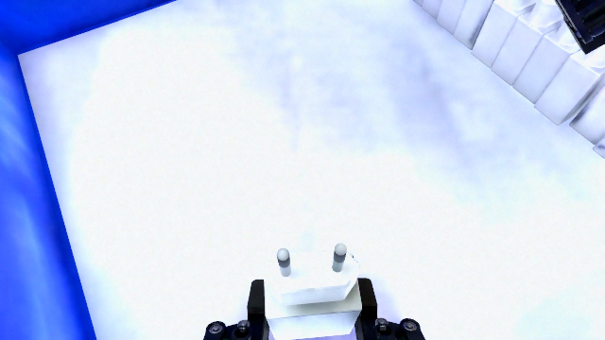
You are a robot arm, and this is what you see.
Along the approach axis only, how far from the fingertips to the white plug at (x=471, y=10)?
7.6 in.

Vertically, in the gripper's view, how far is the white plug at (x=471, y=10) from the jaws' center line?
Up by 4.9 in.

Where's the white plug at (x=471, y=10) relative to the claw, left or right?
Right.

